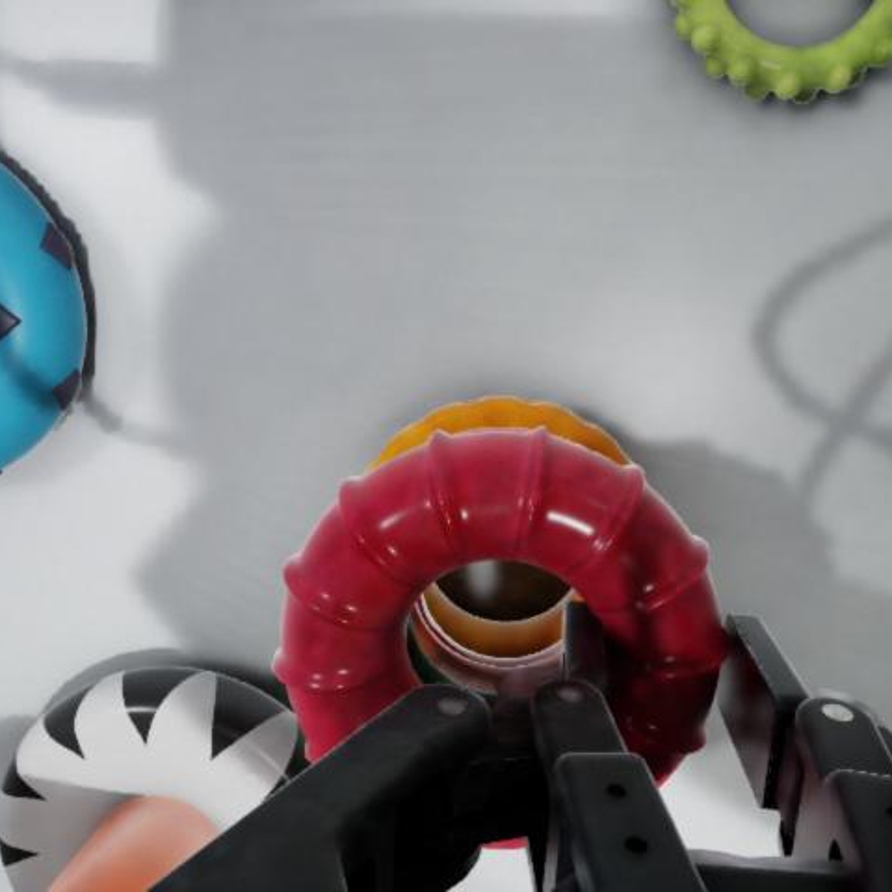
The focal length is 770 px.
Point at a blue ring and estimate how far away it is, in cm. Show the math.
Pixel: (47, 357)
Endpoints: (10, 170), (10, 464)
Span in pixels = 464 - 170 = 294 px
Real span ~ 7.6 cm
Distance from the camera = focal length * real span / span in pixels = 770 * 7.6 / 294 = 19.9 cm
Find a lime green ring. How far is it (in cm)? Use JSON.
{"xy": [725, 58], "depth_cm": 18.8}
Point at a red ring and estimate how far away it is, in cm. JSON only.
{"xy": [341, 593], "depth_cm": 14.8}
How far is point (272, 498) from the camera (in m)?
0.225
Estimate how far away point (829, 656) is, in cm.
23.1
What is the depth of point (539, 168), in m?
0.203
